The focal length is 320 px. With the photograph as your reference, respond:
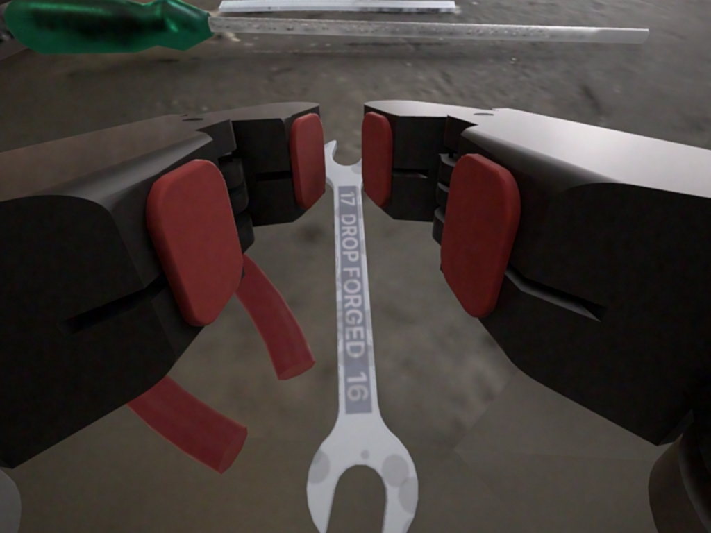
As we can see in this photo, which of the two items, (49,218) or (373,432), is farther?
(373,432)

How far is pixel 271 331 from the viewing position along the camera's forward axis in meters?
0.119

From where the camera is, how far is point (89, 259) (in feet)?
0.162

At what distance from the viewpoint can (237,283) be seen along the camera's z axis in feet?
0.286

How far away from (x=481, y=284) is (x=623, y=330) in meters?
0.024

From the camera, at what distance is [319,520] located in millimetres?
98

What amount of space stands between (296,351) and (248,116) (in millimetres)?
84

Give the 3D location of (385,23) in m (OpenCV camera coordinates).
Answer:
(0.022, -0.176, 0.233)

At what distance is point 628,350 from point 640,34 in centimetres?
31.1

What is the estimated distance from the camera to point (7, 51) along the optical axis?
23.2 cm

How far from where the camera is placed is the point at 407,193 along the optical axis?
0.121m

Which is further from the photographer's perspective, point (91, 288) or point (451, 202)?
point (451, 202)

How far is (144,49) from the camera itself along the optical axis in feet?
0.780

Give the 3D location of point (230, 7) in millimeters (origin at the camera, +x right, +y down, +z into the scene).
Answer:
(-106, -221, 275)

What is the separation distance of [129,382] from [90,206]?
3.4cm

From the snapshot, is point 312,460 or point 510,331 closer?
point 510,331

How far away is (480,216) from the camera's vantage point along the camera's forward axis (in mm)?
67

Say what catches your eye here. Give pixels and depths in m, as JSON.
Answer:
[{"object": "red handled pliers", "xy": [193, 431], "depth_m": 0.102}, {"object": "green handled screwdriver", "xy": [76, 24], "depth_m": 0.215}, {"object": "silver open end spanner", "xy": [346, 447], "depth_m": 0.108}]
